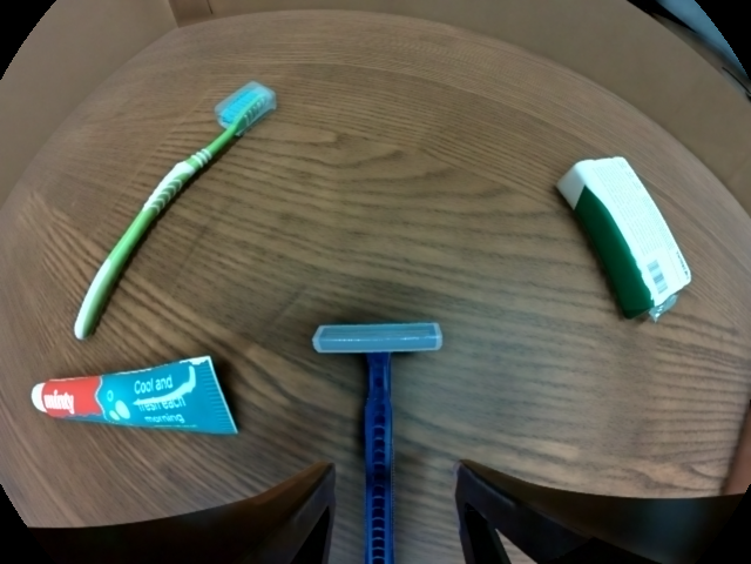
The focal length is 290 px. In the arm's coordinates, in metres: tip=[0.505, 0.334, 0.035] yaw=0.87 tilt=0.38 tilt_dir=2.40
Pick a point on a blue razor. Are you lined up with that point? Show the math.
Blue razor: at (378, 373)
Where the gripper would land: (390, 475)
Error right in the image: about -0.004 m
Error up in the image: about 0.037 m
Image right, in the arm's axes = (cos(yaw), sin(yaw)) = (cos(0.87), sin(0.87)) = (0.645, 0.764)
Image up, in the arm's axes = (-sin(yaw), cos(yaw)) = (-0.764, 0.645)
Move = error right * image right + error up * image up = -0.004 * (0.645, 0.764) + 0.037 * (-0.764, 0.645) = (-0.031, 0.021) m
Target = tip + move = (0.505, 0.334) + (-0.031, 0.021) = (0.474, 0.355) m
Distance to move = sqrt((-0.031)^2 + 0.021^2) = 0.037 m
Lined up (within 0.02 m)? 0.037 >= 0.02, so no
